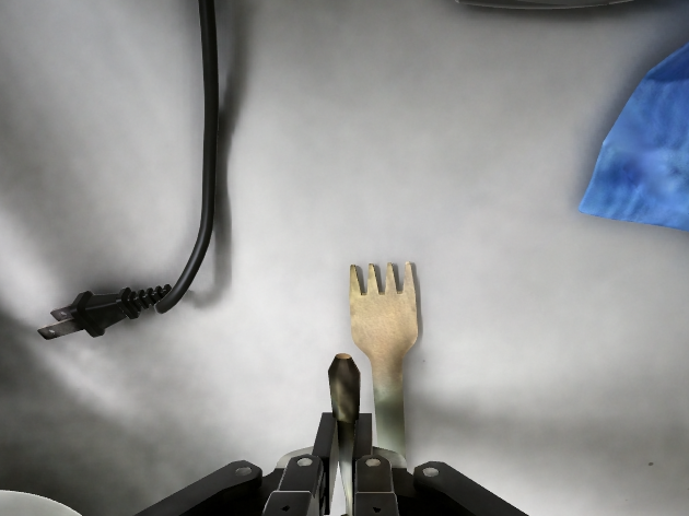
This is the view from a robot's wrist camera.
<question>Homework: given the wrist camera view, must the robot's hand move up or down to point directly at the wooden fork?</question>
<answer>Up</answer>
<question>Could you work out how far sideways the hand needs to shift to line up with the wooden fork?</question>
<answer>1.7cm right</answer>
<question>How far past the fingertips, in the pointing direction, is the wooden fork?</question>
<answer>1.5cm</answer>
